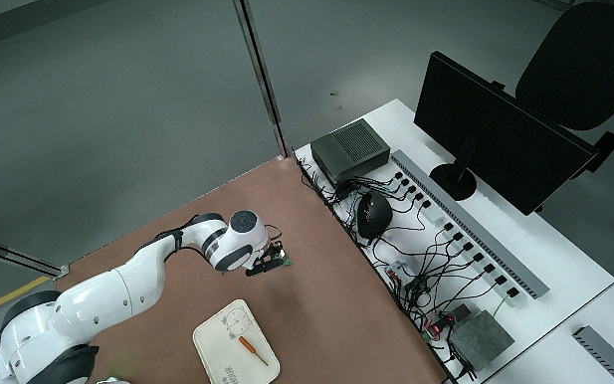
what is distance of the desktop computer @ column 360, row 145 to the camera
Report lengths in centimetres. About 136.2 cm.
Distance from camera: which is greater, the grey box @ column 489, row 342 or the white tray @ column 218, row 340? The white tray is further.
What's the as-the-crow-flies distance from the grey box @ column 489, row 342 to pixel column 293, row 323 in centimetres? I'd say 64.5 cm.
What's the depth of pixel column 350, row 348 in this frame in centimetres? Somewhere near 101.2 cm.
